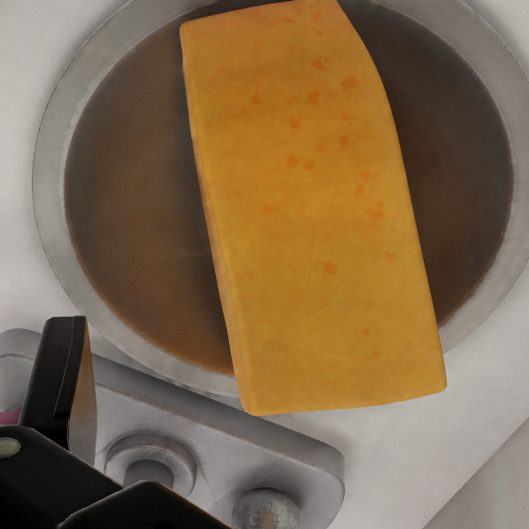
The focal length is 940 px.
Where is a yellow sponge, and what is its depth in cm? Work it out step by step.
Pixel: (288, 157)
Edges: (269, 4), (347, 408)
Size in the image = √((347 - 269)² + (408 - 4)²) = 411 px
True size ≈ 11.5 cm
Depth = focal length × true size / size in the image = 940 × 11.5 / 411 = 26.3 cm
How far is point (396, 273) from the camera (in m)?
0.256
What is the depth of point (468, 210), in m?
0.328
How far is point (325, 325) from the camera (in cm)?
26.1
